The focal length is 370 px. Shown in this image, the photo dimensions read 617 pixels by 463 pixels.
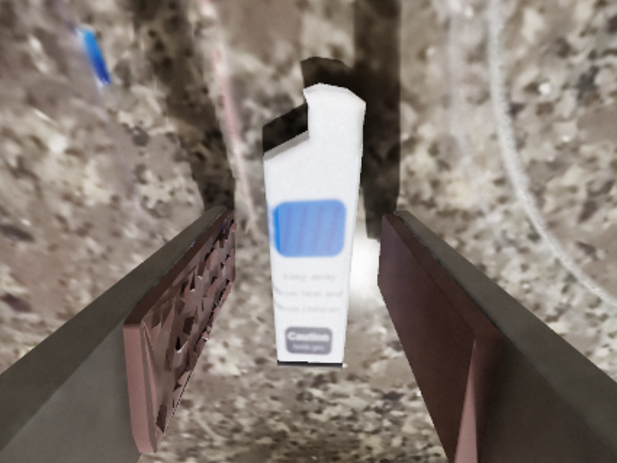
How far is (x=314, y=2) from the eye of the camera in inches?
3.15

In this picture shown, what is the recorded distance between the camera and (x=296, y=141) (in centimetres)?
8.4

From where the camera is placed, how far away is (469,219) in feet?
0.338

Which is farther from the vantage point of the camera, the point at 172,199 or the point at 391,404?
the point at 391,404

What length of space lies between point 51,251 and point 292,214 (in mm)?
77

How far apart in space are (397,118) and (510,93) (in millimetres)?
26

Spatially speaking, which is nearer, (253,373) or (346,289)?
(346,289)

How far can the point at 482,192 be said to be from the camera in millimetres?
100

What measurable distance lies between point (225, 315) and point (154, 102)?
0.220ft

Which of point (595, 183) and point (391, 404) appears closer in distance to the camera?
point (595, 183)

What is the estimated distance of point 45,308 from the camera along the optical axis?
0.118 meters

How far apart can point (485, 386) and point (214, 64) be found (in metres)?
0.083

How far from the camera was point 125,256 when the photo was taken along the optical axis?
4.28 inches

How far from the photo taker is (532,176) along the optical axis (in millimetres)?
98

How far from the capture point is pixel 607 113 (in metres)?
0.091

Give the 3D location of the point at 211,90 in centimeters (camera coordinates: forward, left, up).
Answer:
(8.8, 2.4, 3.4)

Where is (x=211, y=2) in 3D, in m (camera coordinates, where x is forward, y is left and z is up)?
(0.080, 0.022, 0.051)
